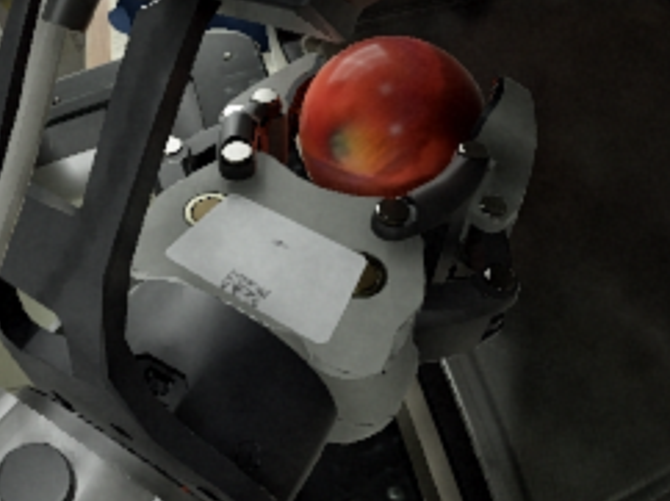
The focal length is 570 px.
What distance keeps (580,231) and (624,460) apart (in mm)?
91

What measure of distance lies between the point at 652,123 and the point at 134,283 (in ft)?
0.799

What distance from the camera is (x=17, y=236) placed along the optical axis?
0.240 feet

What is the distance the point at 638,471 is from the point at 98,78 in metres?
0.308

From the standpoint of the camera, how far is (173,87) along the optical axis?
65mm

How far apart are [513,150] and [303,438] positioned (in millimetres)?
92

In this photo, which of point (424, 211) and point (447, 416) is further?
point (447, 416)

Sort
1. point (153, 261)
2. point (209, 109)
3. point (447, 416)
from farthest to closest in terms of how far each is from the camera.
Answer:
1. point (209, 109)
2. point (447, 416)
3. point (153, 261)

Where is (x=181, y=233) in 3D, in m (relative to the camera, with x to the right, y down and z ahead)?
(-0.036, -0.004, 0.130)

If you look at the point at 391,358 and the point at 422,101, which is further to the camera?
the point at 422,101

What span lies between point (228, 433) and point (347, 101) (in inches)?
4.10

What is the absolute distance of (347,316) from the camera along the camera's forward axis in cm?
11.8

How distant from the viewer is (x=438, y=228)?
0.140 m

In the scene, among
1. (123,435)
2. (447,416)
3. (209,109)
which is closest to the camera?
(123,435)

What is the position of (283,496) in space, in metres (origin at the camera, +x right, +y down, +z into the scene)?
(-0.009, 0.048, 0.105)

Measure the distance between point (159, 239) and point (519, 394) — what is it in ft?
0.427

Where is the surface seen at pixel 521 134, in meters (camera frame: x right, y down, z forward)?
(0.051, -0.030, 0.146)

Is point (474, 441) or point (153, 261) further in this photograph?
point (474, 441)

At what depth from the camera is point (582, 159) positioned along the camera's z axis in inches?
9.27

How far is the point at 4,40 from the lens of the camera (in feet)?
0.234

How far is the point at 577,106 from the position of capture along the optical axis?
251 millimetres

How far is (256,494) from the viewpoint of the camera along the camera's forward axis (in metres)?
0.093

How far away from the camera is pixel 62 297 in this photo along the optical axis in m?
0.073
